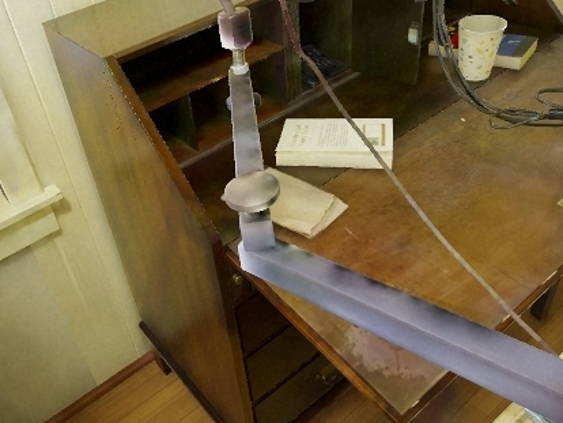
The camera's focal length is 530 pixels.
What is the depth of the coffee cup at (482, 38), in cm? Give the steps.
Actual size: about 13.2 cm
Edge pixels: (482, 14), (482, 79)
Size in the image = 79 - 14 = 65 px
Depth = focal length * actual size / size in the image = 530 * 13.2 / 65 = 107.6 cm
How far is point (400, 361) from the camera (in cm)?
66.8
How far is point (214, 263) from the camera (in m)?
0.83
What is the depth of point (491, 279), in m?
0.74
